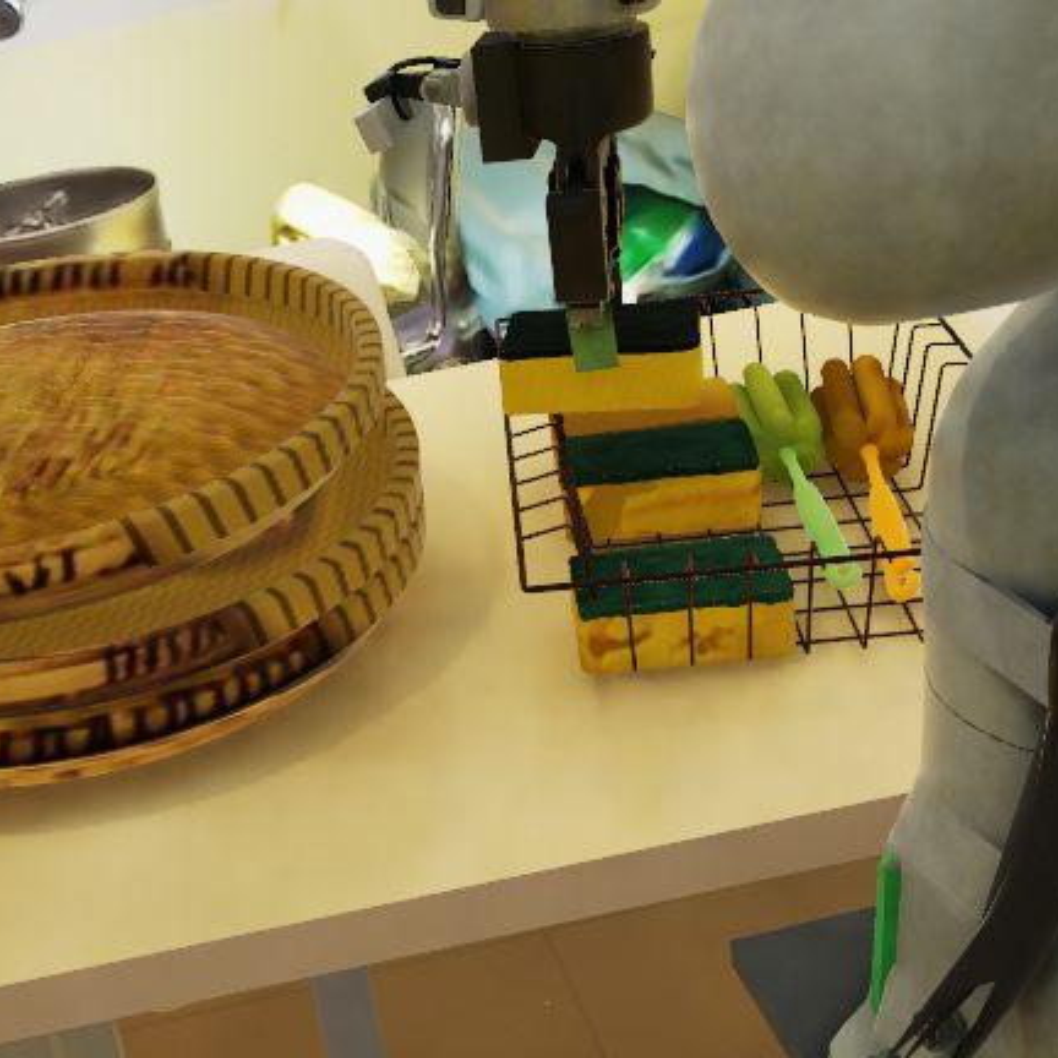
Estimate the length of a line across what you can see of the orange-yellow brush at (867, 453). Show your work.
Physical size ≈ 4.7 cm
Opposite edges: (830, 463), (913, 441)
Size in pixels = √((913 − 830)² + (463 − 441)²) = 86 px
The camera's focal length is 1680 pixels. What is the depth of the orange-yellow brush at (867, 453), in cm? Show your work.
Distance = focal length × physical size ÷ size in pixels = 1680 × 4.7 ÷ 86 = 91.8 cm
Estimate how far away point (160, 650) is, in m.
0.780
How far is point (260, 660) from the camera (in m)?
0.815
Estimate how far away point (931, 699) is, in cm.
52.8
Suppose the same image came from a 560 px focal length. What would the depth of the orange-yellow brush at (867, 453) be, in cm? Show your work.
Distance = focal length × physical size ÷ size in pixels = 560 × 4.7 ÷ 86 = 30.6 cm
